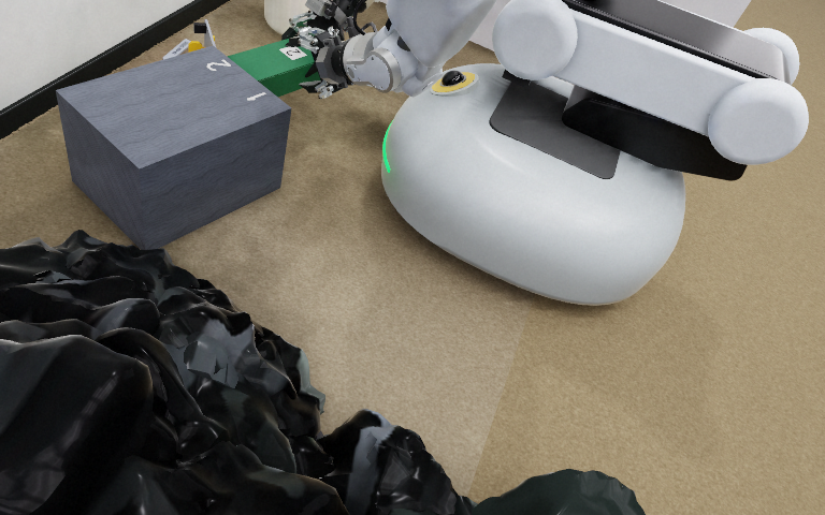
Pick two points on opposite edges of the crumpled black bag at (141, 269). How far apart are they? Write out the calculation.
True size ≈ 21.9 cm
Opposite edges: (58, 245), (199, 286)
Size in the image = √((199 - 58)² + (286 - 245)²) = 147 px
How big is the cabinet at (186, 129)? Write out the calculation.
True size ≈ 37.0 cm
Opposite edges: (76, 185), (268, 89)
Size in the image = √((268 - 76)² + (185 - 89)²) = 215 px
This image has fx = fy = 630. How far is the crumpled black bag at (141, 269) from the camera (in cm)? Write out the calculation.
Depth = focal length · true size / size in the image = 630 · 21.9 / 147 = 93.9 cm
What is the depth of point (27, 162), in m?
1.118
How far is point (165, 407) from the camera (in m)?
0.674
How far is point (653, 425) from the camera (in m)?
1.089
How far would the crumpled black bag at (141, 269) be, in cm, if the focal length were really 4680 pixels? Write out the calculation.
Depth = focal length · true size / size in the image = 4680 · 21.9 / 147 = 697.2 cm
